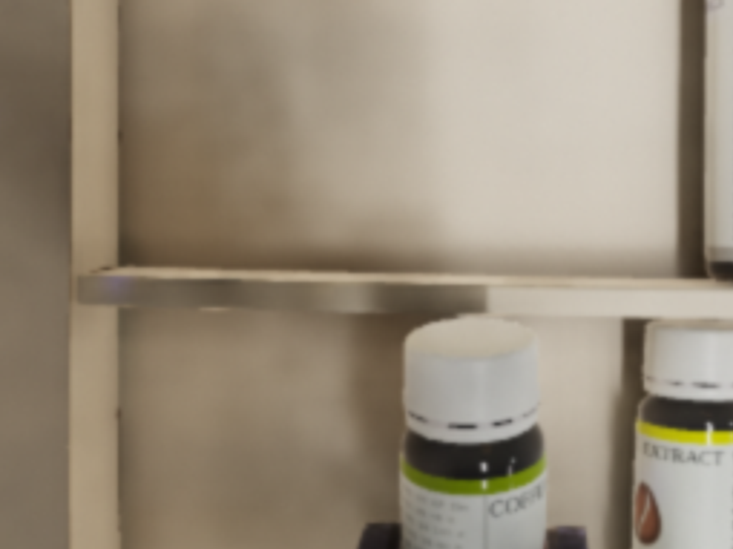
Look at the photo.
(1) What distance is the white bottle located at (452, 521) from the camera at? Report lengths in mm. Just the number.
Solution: 149
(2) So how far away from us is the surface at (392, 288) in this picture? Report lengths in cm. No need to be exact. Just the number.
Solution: 19
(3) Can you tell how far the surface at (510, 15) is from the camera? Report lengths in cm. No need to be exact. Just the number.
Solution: 20
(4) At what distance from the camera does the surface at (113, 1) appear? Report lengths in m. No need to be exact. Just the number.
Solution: 0.21
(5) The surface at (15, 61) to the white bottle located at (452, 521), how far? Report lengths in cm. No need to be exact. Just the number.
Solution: 12
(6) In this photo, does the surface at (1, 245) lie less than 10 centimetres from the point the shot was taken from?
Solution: no
